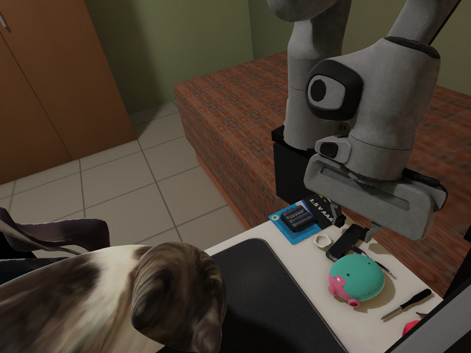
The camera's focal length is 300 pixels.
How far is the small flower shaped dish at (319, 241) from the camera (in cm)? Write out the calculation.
Real span ≈ 3.0 cm
Endpoints: (313, 241), (331, 241)
Span in pixels = 331 - 313 = 18 px
Distance = focal length * real span / span in pixels = 300 * 3.0 / 18 = 50.0 cm
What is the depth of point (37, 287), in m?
0.349
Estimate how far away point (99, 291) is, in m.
0.340
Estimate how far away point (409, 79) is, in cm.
36.5
